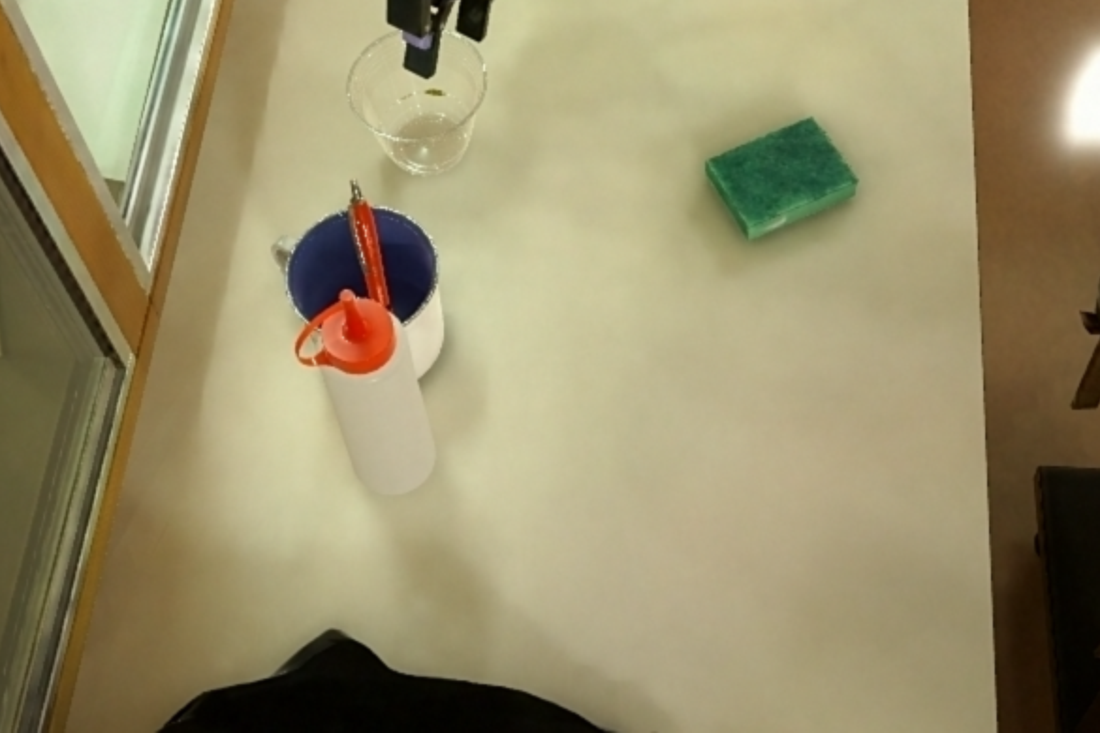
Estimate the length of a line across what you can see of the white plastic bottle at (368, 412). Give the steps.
Real size ≈ 5.1 cm
Endpoints: (338, 422), (420, 395)
Size in pixels = √((420 - 338)² + (422 - 395)²) = 86 px
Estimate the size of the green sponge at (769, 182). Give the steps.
Real size ≈ 8.3 cm
Endpoints: (724, 203), (839, 152)
Size in pixels = √((839 - 724)² + (203 - 152)²) = 126 px
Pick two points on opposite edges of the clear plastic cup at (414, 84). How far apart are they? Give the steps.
Real size ≈ 9.4 cm
Endpoints: (372, 42), (469, 139)
Size in pixels = √((469 - 372)² + (139 - 42)²) = 137 px
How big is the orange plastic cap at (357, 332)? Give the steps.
Real size ≈ 4.5 cm
Endpoints: (326, 364), (383, 307)
Size in pixels = √((383 - 326)² + (364 - 307)²) = 81 px
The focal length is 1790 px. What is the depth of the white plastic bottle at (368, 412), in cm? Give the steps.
Depth = focal length × real size / size in pixels = 1790 × 5.1 / 86 = 106.2 cm
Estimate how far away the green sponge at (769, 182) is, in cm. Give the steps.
Depth = focal length × real size / size in pixels = 1790 × 8.3 / 126 = 117.9 cm
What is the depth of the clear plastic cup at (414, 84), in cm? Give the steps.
Depth = focal length × real size / size in pixels = 1790 × 9.4 / 137 = 122.8 cm
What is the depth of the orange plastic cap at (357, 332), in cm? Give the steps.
Depth = focal length × real size / size in pixels = 1790 × 4.5 / 81 = 99.4 cm
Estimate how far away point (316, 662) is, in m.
1.02
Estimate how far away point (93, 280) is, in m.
1.00
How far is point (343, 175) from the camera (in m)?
1.26
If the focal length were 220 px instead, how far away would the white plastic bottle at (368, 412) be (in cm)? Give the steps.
Depth = focal length × real size / size in pixels = 220 × 5.1 / 86 = 13.0 cm
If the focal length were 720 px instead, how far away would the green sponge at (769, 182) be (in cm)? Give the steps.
Depth = focal length × real size / size in pixels = 720 × 8.3 / 126 = 47.4 cm
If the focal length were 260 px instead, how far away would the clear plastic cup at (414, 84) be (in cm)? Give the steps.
Depth = focal length × real size / size in pixels = 260 × 9.4 / 137 = 17.8 cm
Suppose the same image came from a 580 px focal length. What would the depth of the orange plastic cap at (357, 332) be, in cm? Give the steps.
Depth = focal length × real size / size in pixels = 580 × 4.5 / 81 = 32.2 cm
